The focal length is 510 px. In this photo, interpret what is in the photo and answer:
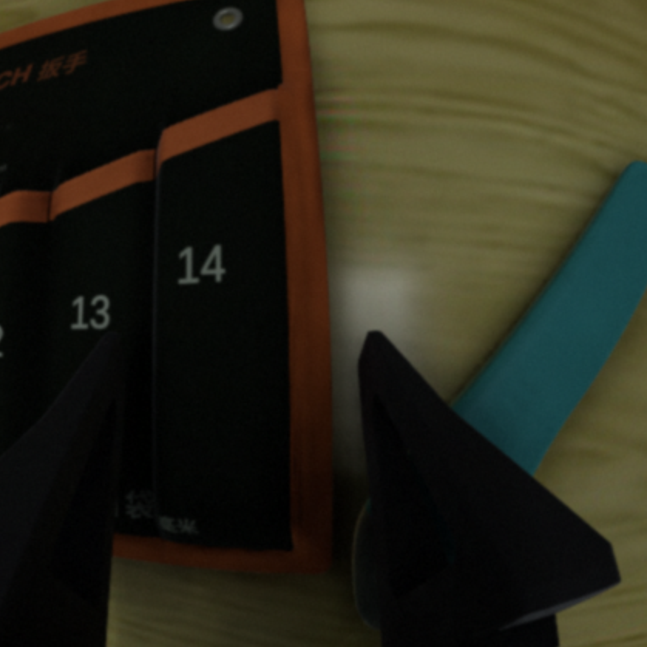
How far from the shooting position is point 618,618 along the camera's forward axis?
0.431ft

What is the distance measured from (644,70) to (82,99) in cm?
21.0

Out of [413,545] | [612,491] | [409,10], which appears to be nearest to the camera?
[413,545]

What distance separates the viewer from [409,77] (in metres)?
0.154

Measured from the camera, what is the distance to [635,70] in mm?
149

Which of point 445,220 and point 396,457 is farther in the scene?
point 445,220

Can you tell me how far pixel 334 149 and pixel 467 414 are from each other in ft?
0.287

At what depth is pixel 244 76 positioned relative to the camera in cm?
15.6

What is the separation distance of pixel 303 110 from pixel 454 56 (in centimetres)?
5.9

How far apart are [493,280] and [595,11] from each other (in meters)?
0.117

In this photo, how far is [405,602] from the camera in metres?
0.098

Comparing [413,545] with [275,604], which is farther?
[275,604]

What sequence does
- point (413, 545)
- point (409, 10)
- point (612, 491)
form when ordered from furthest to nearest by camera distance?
point (409, 10) > point (612, 491) > point (413, 545)

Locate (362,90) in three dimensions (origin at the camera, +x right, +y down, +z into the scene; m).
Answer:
(0.015, -0.074, 0.154)

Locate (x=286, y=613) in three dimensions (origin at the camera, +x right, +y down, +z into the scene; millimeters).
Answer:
(-7, 88, 138)

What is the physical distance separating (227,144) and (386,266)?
0.187 feet

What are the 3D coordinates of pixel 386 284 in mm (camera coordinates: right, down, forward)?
(18, -11, 147)

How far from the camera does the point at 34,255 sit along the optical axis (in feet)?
0.456

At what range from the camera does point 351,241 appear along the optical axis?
0.490 ft

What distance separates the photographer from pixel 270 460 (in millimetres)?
123

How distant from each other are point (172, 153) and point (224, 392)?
0.067 meters

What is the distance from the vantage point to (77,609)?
0.255 feet
